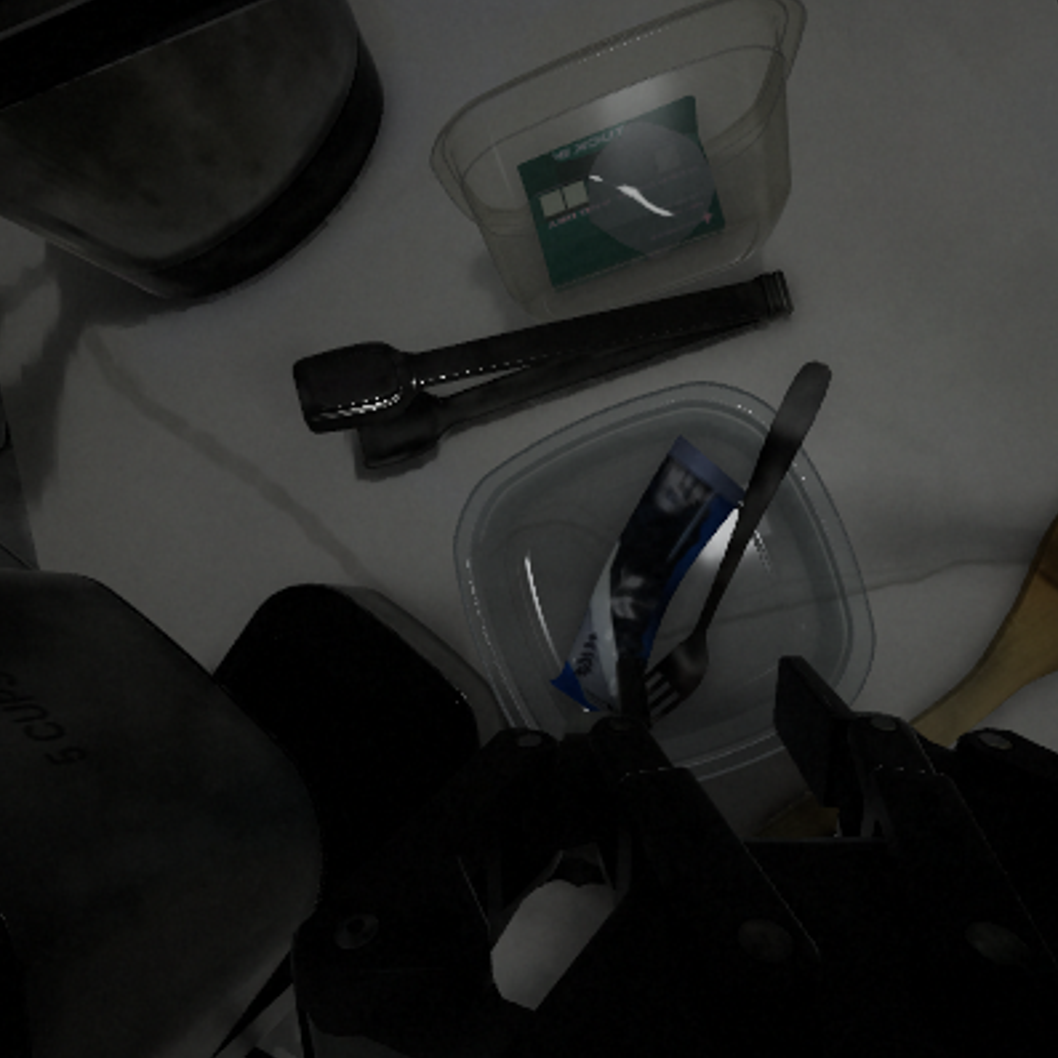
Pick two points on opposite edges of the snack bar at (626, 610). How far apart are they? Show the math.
True span ≈ 13.3 cm
Edge pixels: (576, 700), (711, 464)
Span in the image = √((711 - 576)² + (700 - 464)²) = 272 px
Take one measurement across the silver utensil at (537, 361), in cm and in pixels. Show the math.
True span ≈ 23.8 cm
Edge pixels: (305, 420), (790, 299)
Span in the image = √((790 - 305)² + (420 - 299)²) = 500 px
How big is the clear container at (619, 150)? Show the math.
True span ≈ 12.6 cm
Edge pixels: (479, 228), (788, 104)
Span in the image = √((788 - 479)² + (228 - 104)²) = 333 px
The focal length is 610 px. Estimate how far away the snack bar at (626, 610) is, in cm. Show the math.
Distance = focal length · true span / span in the image = 610 · 13.3 / 272 = 29.8 cm
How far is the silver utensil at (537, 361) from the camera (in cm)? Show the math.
Distance = focal length · true span / span in the image = 610 · 23.8 / 500 = 29.0 cm
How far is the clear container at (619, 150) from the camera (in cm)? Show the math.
Distance = focal length · true span / span in the image = 610 · 12.6 / 333 = 23.1 cm
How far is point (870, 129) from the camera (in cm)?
30.4
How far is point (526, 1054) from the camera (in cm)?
6.2
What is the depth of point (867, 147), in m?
0.304
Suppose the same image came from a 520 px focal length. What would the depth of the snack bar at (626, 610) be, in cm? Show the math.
Distance = focal length · true span / span in the image = 520 · 13.3 / 272 = 25.4 cm
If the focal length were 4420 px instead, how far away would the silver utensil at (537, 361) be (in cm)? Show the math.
Distance = focal length · true span / span in the image = 4420 · 23.8 / 500 = 210.4 cm
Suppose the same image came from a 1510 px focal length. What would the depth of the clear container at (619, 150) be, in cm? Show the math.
Distance = focal length · true span / span in the image = 1510 · 12.6 / 333 = 57.1 cm
